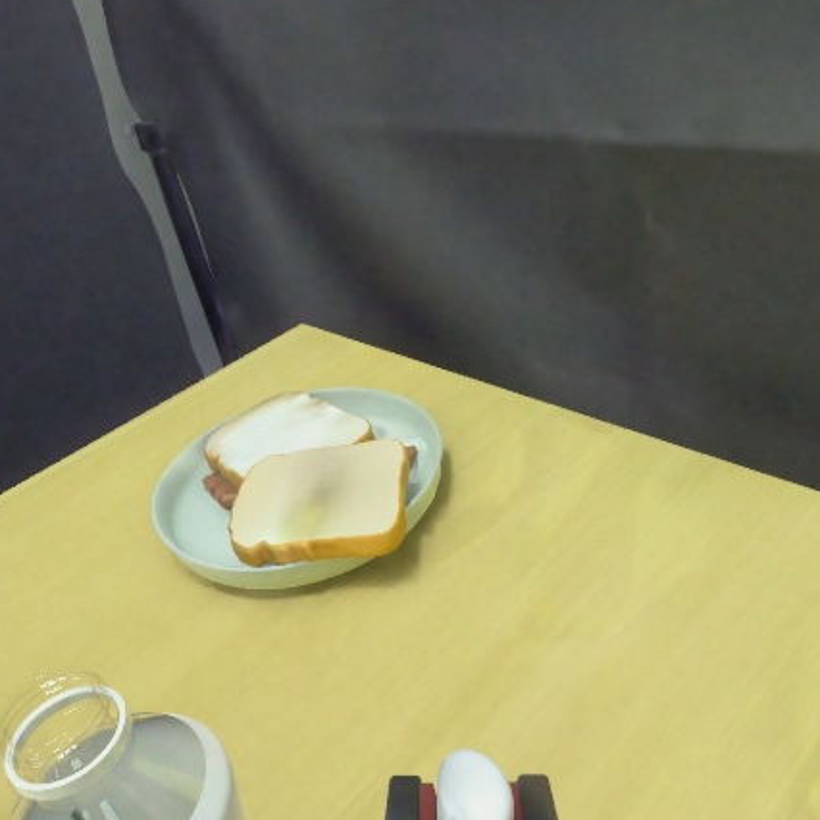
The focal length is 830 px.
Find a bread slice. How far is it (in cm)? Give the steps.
Location: (280, 509)
Edge pixels: (231, 510), (405, 495)
Size in pixels = sqrt((405 - 231)^2 + (510 - 495)^2) = 175 px
Actual size ≈ 11.2 cm
Distance = focal length * actual size / size in pixels = 830 * 11.2 / 175 = 53.1 cm
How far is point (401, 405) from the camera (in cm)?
64.3
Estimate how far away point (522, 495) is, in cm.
57.2
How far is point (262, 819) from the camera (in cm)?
40.3
